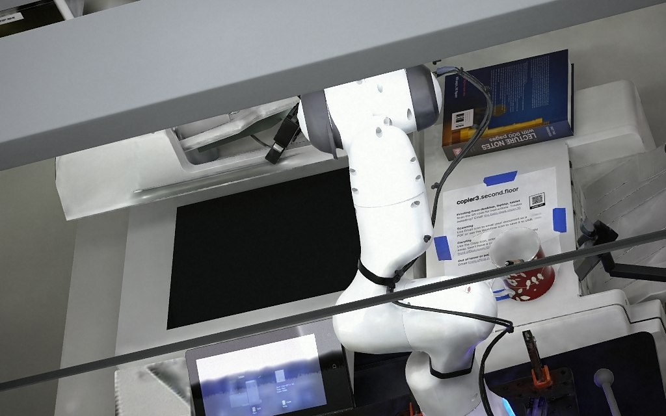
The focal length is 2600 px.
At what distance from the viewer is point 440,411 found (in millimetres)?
4039

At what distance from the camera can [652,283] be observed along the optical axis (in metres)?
4.502

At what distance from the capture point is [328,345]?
455.1 cm

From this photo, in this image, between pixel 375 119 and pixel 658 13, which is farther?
pixel 658 13

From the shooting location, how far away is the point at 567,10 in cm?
302.4

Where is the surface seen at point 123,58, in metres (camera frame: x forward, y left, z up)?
(3.220, 0.260, 0.186)

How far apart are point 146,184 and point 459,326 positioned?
856 mm

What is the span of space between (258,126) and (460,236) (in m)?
0.414

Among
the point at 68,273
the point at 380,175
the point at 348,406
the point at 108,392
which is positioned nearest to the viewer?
the point at 380,175

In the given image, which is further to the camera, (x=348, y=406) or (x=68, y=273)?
(x=68, y=273)

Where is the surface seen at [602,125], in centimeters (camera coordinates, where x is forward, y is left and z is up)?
(473.0, -49.1, 15.0)

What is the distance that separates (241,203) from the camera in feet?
16.054

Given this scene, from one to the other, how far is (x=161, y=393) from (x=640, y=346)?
0.901 m

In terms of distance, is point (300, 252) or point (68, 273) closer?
point (300, 252)

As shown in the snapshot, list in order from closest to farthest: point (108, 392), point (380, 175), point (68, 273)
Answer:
point (380, 175) < point (108, 392) < point (68, 273)

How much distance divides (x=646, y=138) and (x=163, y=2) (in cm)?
173.4

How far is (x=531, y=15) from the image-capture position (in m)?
3.030

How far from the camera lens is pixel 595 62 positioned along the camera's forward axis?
5.019 metres

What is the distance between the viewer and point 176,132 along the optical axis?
184.14 inches

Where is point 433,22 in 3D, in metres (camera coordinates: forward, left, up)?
(3.061, -0.118, 0.219)

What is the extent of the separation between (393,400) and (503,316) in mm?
263

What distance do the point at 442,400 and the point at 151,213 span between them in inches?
43.78

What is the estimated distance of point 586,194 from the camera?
4.772 metres
